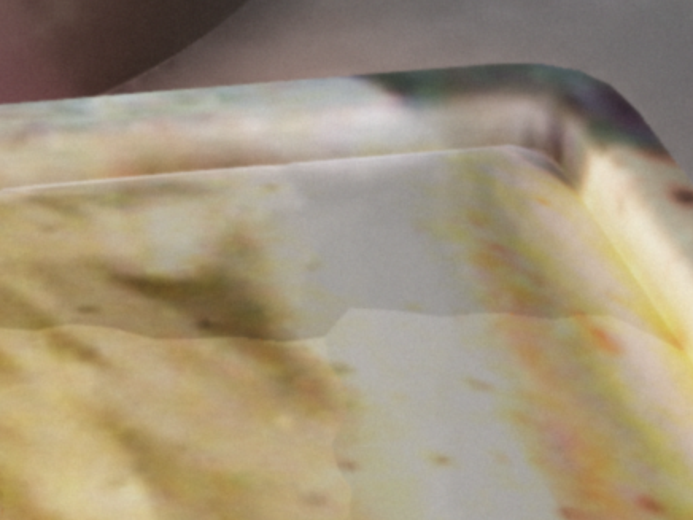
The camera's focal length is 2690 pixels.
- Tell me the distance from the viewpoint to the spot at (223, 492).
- 33.8 centimeters.
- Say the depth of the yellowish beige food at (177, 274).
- 37.9 centimeters.
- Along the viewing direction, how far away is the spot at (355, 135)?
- 42.1 centimeters.
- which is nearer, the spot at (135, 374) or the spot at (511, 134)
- The spot at (135, 374).
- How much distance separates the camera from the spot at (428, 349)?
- 36.6 centimeters.
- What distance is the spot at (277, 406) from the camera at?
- 35.3 centimeters.
